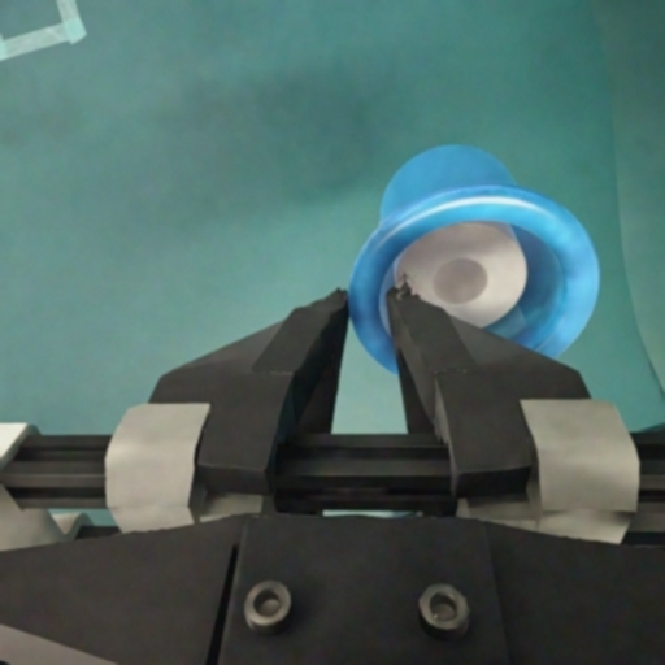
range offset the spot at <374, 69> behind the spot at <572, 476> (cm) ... 28
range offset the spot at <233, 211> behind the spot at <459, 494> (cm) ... 27
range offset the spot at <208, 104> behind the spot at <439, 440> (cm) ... 26
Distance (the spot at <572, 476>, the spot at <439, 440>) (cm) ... 2
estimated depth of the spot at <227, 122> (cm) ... 35
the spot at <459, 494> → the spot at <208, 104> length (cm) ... 34
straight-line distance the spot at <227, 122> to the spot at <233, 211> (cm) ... 6
